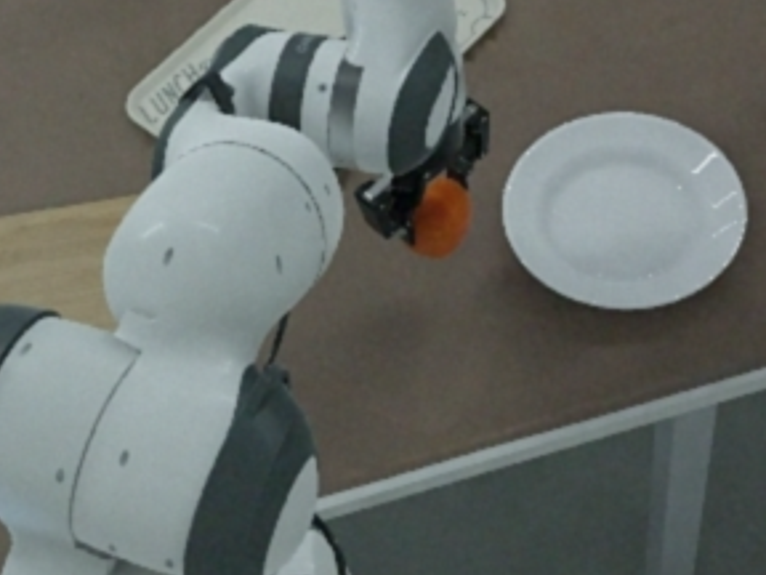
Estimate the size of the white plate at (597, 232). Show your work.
Physical size ~ 22.4 cm
Opposite edges: (503, 210), (747, 210)
Apparent size = 747 - 503 = 244 px
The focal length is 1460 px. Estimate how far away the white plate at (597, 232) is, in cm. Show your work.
Depth = focal length * physical size / apparent size = 1460 * 22.4 / 244 = 134.0 cm
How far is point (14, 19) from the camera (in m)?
1.774
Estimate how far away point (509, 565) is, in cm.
200.5
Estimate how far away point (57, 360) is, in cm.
76.7
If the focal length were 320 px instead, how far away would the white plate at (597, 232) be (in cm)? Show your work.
Depth = focal length * physical size / apparent size = 320 * 22.4 / 244 = 29.4 cm
